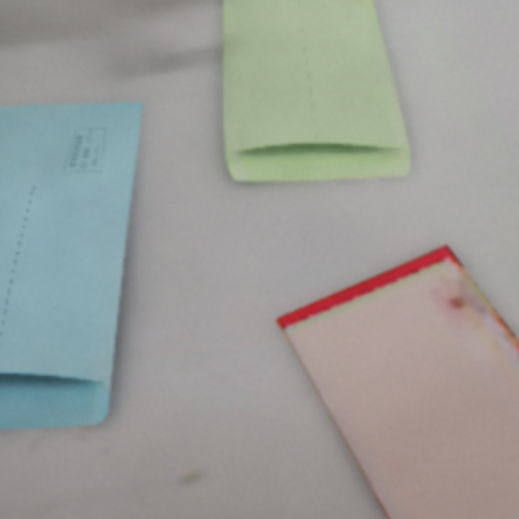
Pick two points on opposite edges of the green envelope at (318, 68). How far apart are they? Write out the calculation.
Physical size ≈ 11.1 cm
Edges: (223, 75), (389, 63)
Size in pixels = √((389 − 223)² + (75 − 63)²) = 166 px
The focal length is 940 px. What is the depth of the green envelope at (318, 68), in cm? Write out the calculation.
Depth = focal length × physical size / size in pixels = 940 × 11.1 / 166 = 62.9 cm
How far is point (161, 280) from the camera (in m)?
0.521
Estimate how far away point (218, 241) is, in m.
0.539
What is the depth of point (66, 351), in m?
0.472
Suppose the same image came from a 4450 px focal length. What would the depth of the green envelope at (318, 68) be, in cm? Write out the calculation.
Depth = focal length × physical size / size in pixels = 4450 × 11.1 / 166 = 297.6 cm
